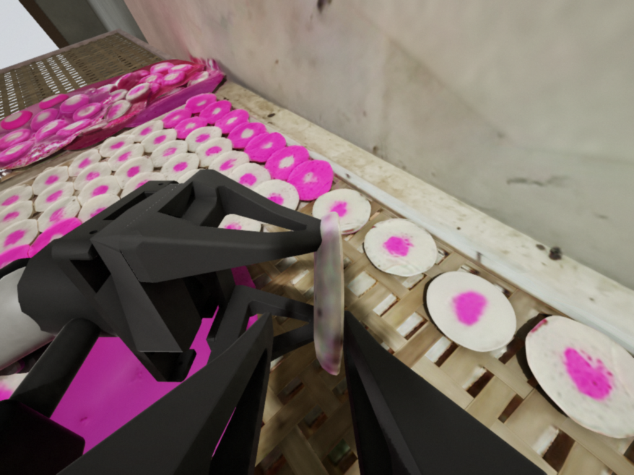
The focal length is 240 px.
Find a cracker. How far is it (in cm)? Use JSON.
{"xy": [241, 135], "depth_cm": 47.7}
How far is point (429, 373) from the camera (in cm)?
22.2
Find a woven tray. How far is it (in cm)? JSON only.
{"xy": [62, 87], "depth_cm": 90.4}
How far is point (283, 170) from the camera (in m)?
0.40
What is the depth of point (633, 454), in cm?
19.1
